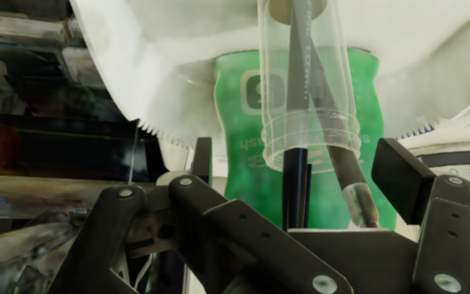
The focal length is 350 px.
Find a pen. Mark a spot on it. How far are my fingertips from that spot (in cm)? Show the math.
Where the fingertips would meet: at (290, 147), depth: about 16.9 cm
Pen: at (363, 217), depth: about 13.3 cm
Ahead = object depth - fingertip depth = 13.3 - 16.9 = -3.6 cm
Right of the fingertips: about 2.2 cm
Down from the fingertips: about 2.7 cm
Total distance = sqrt(ahead^2 + right^2 + down^2) = sqrt((-3.6)^2 + 2.2^2 + 2.7^2) = 5.0 cm
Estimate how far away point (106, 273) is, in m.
0.08
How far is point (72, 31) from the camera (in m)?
1.06
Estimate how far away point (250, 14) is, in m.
0.21
